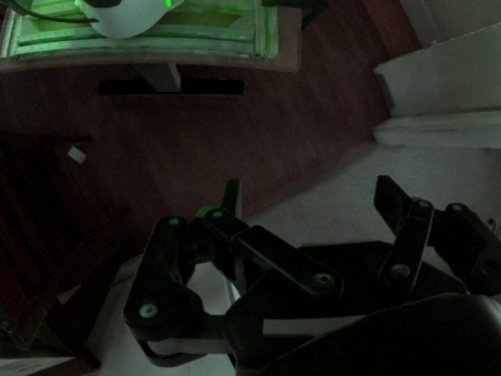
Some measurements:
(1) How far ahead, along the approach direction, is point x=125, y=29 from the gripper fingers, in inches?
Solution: 8.9
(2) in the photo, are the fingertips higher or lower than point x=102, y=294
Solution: higher
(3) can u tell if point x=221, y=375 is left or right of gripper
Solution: left
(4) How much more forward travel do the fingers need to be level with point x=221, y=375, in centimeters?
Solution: 4.9
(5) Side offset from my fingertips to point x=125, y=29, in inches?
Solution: 8.9 to the left
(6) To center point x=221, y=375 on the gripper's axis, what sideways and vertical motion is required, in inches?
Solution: 3.8 to the left / 15.0 down
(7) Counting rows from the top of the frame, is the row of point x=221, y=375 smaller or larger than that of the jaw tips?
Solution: larger
